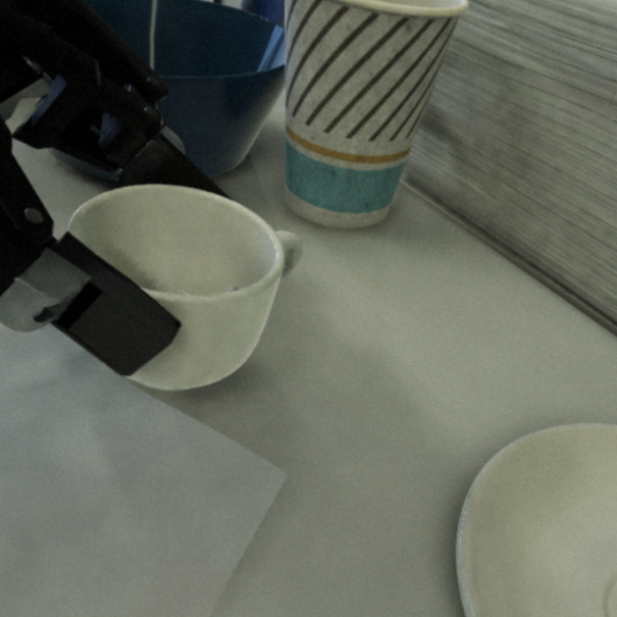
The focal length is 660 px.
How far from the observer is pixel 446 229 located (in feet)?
1.157

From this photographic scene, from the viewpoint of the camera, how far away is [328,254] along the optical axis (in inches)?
12.57

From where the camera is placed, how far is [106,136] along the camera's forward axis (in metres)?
0.223

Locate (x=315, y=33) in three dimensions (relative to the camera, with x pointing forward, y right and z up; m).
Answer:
(0.280, 0.003, 0.120)

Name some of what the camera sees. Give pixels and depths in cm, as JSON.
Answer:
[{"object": "paper cup", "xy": [358, 144], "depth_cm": 30.7}]

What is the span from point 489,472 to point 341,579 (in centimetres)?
5.1

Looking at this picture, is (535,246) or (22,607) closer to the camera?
(22,607)

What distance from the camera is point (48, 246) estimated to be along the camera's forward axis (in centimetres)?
16.0

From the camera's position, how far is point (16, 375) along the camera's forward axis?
0.233 metres

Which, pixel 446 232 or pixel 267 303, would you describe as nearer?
pixel 267 303

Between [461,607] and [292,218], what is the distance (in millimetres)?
212

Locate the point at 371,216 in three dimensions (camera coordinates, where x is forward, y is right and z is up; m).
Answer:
(0.341, 0.034, 0.048)

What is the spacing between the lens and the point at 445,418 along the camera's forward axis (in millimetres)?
238

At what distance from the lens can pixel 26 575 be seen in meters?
0.177

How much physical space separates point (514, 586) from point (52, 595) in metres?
0.118

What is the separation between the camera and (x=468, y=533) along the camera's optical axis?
17.4 centimetres

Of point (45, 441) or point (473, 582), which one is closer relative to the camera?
point (473, 582)

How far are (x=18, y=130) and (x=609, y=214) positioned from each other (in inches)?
9.29
